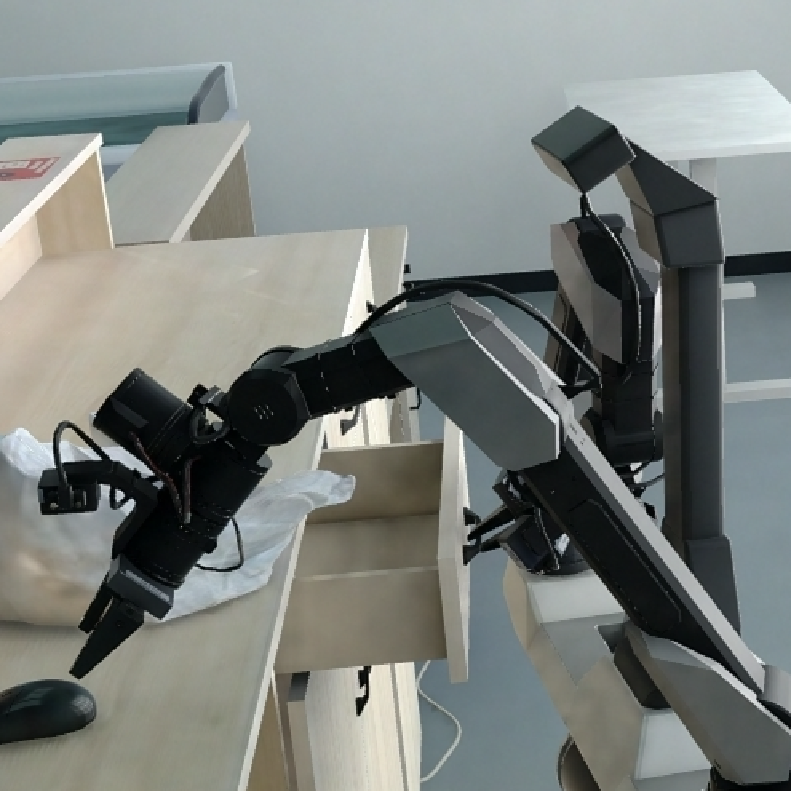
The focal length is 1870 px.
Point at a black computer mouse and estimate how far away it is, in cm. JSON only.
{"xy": [48, 710], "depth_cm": 145.0}
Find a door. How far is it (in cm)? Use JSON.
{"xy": [331, 785], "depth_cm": 200.4}
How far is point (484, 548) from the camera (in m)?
2.021
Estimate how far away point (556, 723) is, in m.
3.553
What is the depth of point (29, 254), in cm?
298.1
